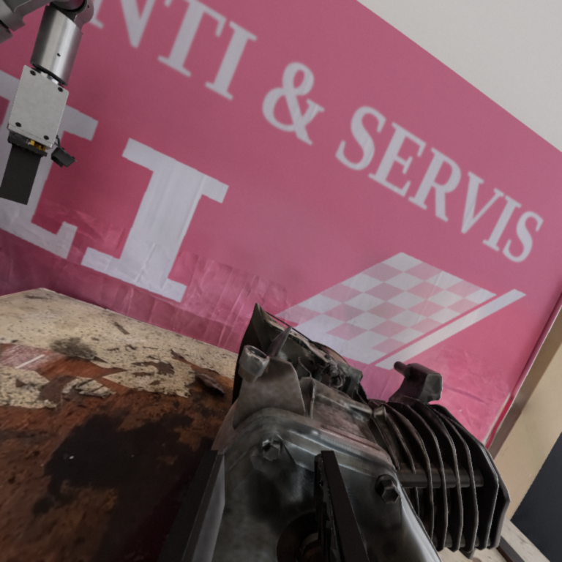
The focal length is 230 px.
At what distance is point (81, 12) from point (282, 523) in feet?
2.155

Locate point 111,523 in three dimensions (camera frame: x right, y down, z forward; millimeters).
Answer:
(-145, 208, 201)

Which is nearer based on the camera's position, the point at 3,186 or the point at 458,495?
the point at 458,495

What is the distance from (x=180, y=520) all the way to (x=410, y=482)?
171 millimetres

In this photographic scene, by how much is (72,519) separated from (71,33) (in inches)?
23.55

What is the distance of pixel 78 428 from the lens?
0.868 feet

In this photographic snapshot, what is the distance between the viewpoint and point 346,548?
77 millimetres

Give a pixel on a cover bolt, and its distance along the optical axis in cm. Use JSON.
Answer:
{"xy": [271, 445], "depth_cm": 14.6}

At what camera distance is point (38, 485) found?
204 millimetres

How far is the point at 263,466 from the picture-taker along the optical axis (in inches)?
5.87

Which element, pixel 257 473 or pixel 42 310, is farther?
pixel 42 310

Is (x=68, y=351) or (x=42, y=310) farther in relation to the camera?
(x=42, y=310)

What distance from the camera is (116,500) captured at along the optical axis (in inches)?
8.57

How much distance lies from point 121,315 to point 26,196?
11.34 inches

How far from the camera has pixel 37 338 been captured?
1.209 ft

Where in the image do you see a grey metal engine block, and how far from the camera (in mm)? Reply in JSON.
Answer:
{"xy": [434, 476], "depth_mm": 175}

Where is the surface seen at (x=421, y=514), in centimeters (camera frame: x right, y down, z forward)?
(10.8, 17.9, 18.0)

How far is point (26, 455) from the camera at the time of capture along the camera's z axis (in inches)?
8.70

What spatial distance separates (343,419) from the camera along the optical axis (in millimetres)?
199
